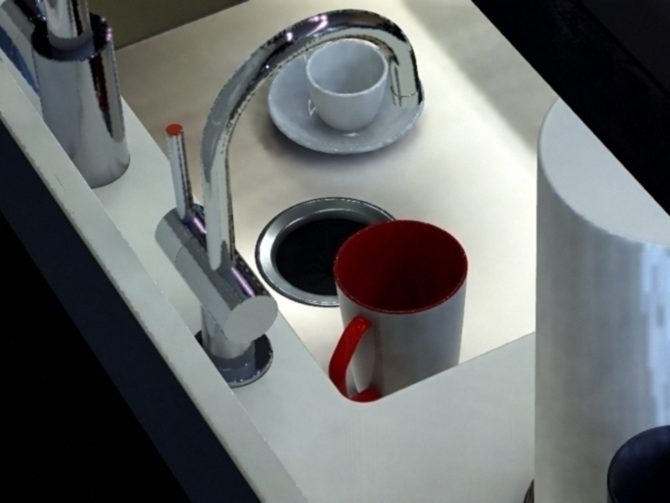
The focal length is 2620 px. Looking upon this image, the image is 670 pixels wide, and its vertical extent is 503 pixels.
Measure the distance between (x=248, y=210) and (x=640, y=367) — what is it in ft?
2.337

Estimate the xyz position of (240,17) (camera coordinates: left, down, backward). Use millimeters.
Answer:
(77, -189, -2126)

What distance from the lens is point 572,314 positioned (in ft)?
4.298

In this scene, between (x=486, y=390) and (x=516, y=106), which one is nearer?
(x=486, y=390)

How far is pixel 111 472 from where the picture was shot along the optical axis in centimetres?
175.8

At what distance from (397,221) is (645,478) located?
582mm

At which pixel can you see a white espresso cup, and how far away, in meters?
(356,86), 2.045 meters

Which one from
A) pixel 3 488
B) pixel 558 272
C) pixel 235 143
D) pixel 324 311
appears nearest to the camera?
pixel 558 272

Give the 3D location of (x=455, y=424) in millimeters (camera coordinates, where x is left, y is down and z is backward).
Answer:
(-73, 105, -1590)

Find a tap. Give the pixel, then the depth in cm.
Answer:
(236, 296), 155.8 cm

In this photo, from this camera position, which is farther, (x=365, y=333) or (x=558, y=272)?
(x=365, y=333)

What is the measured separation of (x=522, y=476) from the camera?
1.559 m

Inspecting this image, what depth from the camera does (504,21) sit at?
2.961 ft

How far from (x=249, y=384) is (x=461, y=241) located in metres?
0.367

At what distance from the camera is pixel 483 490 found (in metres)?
1.553

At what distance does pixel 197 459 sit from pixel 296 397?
115 millimetres

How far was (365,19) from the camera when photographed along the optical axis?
1.516 meters

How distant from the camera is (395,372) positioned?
178.2 centimetres

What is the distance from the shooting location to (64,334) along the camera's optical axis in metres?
1.728
